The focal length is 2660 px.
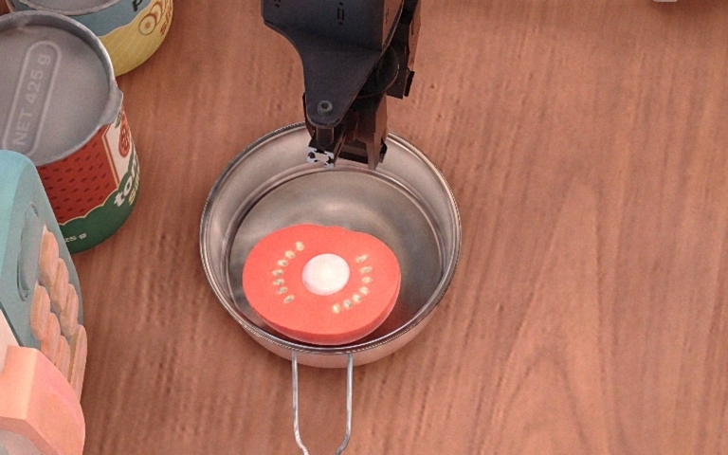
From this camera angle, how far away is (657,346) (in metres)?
1.016

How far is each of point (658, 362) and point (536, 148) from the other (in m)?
0.102

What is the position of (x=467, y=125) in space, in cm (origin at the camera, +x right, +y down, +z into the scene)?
(4.1, -4.1, 106.0)

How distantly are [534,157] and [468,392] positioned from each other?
0.103m

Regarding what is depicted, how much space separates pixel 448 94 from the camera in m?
1.066

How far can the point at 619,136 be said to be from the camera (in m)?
1.055

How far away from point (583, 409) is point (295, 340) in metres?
0.113

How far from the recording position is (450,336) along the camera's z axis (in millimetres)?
1022

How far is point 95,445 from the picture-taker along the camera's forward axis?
1.010m

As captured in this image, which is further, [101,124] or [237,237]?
[237,237]

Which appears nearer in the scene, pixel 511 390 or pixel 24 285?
pixel 24 285

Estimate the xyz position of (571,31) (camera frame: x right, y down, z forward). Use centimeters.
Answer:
(8.4, -7.9, 107.6)

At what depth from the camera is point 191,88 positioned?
3.521 feet

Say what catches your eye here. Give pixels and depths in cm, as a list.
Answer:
- tomato (293,270): 100.3 cm

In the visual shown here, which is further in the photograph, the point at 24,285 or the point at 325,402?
the point at 325,402

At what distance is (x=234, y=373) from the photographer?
1.020 metres

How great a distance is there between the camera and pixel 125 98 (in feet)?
3.519

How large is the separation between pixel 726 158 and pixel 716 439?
0.118 m
